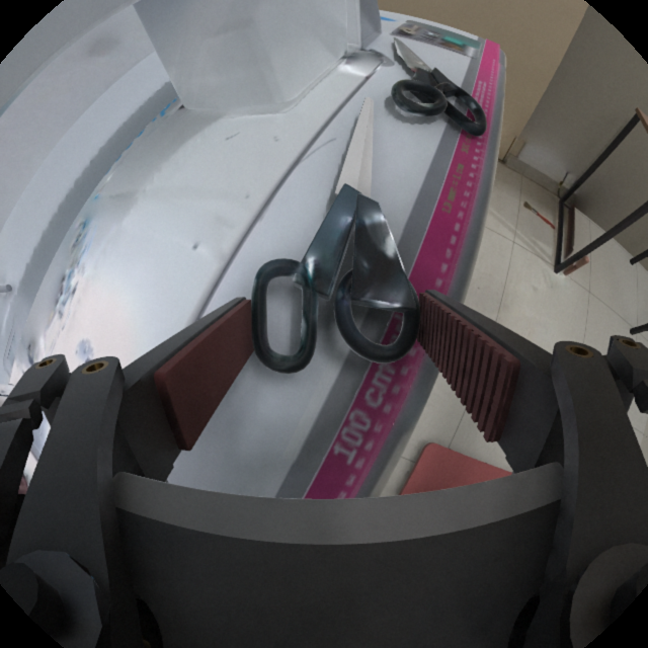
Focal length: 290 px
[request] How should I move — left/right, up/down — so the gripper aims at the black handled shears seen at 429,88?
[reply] 75 millimeters to the right; 163 millimeters up
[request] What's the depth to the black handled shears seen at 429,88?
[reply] 162 millimeters
